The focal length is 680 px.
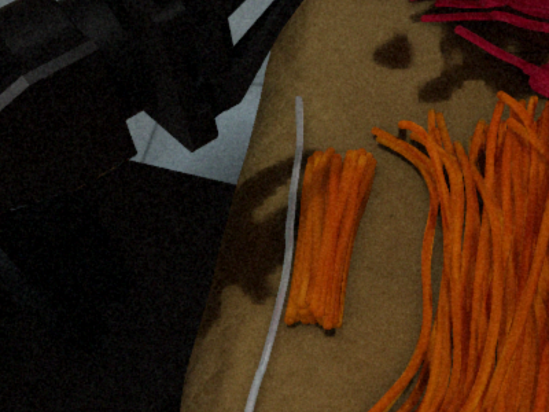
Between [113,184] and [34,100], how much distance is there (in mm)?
1017

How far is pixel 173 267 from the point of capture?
111.8 cm

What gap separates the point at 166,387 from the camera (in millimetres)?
993

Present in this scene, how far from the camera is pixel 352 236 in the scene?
491 mm

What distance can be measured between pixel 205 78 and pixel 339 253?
0.692ft

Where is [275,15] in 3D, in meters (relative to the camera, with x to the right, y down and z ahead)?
(0.000, -0.086, 0.318)

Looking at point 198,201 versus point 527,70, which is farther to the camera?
point 198,201

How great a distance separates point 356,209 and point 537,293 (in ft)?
0.442

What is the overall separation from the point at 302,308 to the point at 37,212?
570 mm

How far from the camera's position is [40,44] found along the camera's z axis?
10.04 inches

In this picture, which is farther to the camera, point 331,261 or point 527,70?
point 527,70

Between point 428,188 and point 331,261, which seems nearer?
point 331,261

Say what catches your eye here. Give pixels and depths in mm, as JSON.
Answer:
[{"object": "thin white rod", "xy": [299, 142], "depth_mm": 549}]

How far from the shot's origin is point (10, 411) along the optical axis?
1.001m

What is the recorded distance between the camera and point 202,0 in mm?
273

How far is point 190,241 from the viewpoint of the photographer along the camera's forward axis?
45.08 inches

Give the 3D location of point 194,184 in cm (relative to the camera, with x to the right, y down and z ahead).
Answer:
(-14.5, -3.7, 121.6)

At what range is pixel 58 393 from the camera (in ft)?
3.310
